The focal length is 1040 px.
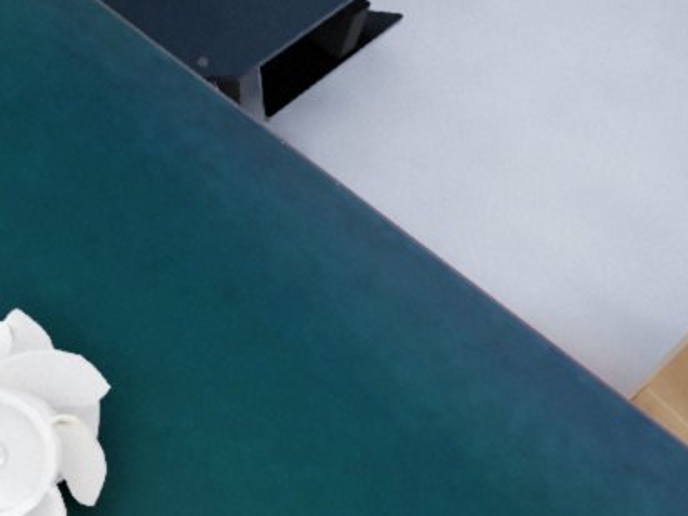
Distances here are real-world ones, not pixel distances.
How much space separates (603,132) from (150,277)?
1.292 m

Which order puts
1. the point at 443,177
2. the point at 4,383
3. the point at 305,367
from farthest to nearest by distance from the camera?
the point at 443,177, the point at 305,367, the point at 4,383

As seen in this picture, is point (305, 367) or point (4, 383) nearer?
point (4, 383)

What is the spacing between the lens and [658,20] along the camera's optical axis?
1666 mm

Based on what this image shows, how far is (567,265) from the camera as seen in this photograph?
1.329 m

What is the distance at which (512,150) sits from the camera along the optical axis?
1421mm

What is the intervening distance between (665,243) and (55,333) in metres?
1.238

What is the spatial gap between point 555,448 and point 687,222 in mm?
1221

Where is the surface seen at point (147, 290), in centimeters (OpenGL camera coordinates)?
(-5.2, -0.8, -27.1)

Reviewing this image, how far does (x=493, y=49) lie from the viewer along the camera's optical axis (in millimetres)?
1530

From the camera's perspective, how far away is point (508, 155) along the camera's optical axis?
1.414m

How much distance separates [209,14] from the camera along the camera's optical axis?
1.051 meters

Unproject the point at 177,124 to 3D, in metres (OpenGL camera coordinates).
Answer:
(-0.049, 0.039, -0.307)

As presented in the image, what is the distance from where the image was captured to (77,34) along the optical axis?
12.48 inches

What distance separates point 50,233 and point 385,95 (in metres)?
1.173

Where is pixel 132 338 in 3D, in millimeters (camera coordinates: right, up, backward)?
(-54, -21, -262)

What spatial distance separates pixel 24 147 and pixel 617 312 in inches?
43.59

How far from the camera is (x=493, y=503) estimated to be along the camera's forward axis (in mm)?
263

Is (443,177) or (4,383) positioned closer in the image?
(4,383)

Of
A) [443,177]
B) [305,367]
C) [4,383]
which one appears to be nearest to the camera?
[4,383]

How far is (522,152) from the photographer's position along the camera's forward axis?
142.4cm

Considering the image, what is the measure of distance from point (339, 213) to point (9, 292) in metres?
0.097

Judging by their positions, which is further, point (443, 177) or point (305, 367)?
point (443, 177)
